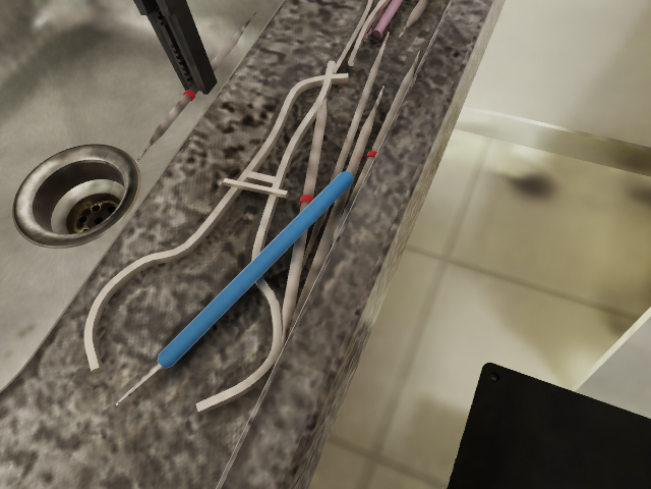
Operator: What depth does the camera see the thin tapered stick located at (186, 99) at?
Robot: Approximately 34.2 cm.
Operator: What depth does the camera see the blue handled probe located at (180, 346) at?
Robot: Approximately 20.8 cm.
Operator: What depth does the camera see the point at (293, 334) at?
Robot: Approximately 19.5 cm.
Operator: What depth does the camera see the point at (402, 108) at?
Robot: Approximately 24.7 cm.
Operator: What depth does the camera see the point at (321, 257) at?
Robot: Approximately 22.6 cm.
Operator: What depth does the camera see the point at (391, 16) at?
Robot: Approximately 30.3 cm.
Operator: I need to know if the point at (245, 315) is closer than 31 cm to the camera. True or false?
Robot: True.
